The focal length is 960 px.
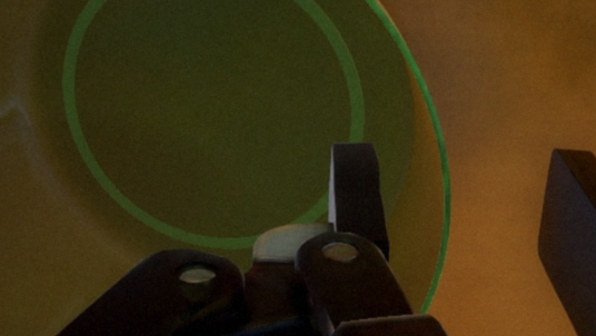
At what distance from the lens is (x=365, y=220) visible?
139 millimetres

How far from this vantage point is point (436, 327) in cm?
10.1

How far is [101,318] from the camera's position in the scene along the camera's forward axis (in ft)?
0.358

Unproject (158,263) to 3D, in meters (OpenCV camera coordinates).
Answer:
(-0.017, 0.012, 0.121)

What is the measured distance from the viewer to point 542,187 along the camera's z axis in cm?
21.3

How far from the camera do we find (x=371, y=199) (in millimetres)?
145

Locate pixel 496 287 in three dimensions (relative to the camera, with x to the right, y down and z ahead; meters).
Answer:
(0.047, 0.028, 0.225)

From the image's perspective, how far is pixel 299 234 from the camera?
14.0 cm

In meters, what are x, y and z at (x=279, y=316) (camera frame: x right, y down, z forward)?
(-0.002, 0.019, 0.120)

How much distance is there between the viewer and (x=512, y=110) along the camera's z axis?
208 millimetres

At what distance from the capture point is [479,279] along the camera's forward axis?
225mm

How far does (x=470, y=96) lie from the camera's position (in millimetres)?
209
